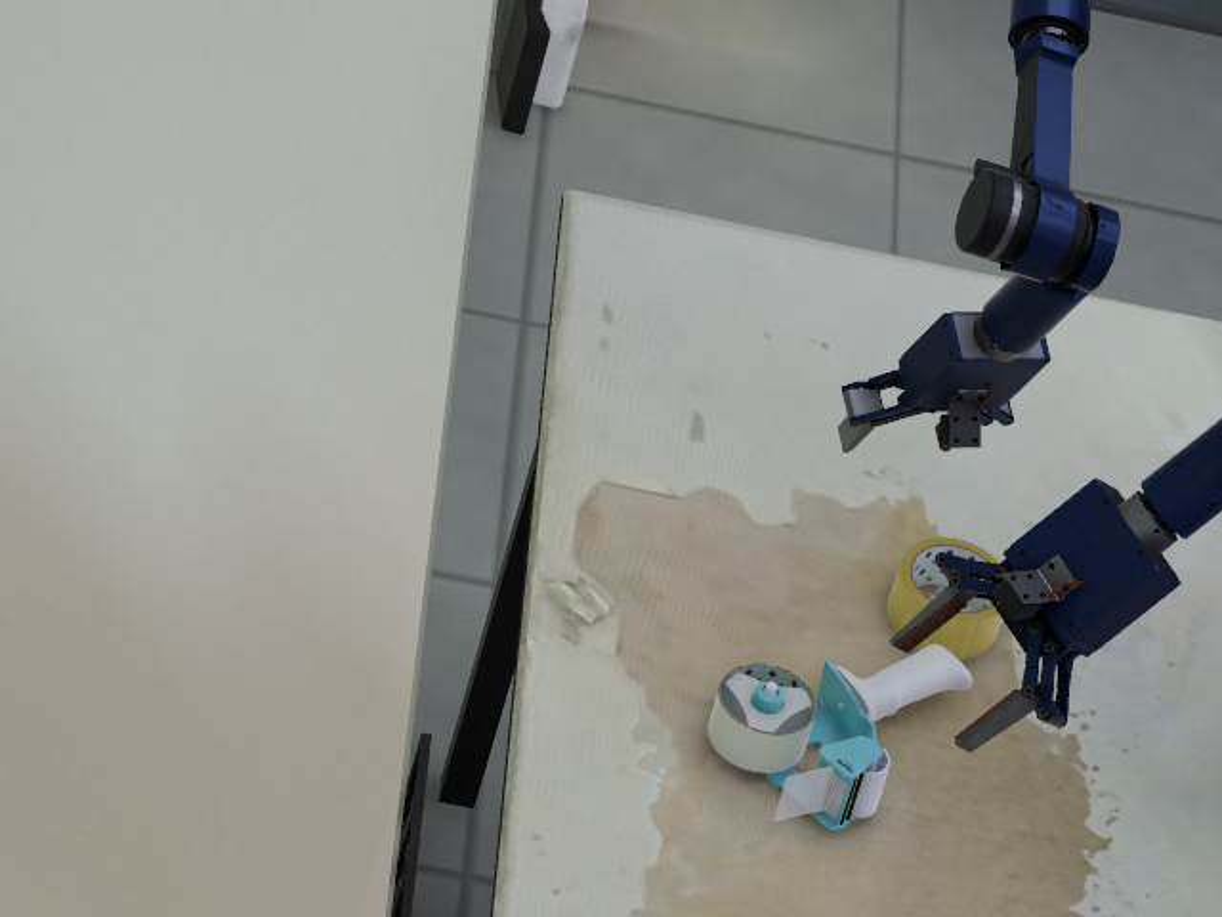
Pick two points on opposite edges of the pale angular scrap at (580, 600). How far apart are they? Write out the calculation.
Physical span ≈ 5.0 cm
Edges: (552, 584), (603, 614)
Apparent span = √((603 - 552)² + (614 - 584)²) = 59 px
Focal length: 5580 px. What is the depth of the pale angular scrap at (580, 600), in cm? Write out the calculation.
Distance = focal length · physical span / apparent span = 5580 · 5.0 / 59 = 472.9 cm
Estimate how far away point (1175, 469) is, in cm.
364.8
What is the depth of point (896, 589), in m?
4.637
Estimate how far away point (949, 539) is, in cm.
466.9
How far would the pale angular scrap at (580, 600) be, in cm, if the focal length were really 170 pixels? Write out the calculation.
Distance = focal length · physical span / apparent span = 170 · 5.0 / 59 = 14.4 cm
